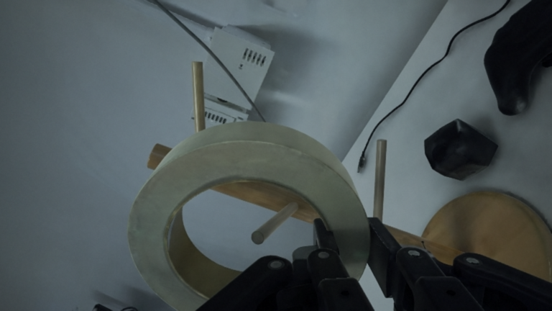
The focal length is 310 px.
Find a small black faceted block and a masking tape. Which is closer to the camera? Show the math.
Small black faceted block: pixel (453, 142), depth ≈ 35.8 cm
Masking tape: pixel (158, 230), depth ≈ 14.6 cm
Depths: 14.6 < 35.8
Answer: masking tape
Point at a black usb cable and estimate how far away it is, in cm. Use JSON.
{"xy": [361, 161], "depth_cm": 65.6}
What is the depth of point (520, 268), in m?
0.278
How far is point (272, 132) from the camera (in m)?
0.138
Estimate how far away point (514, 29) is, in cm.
33.7
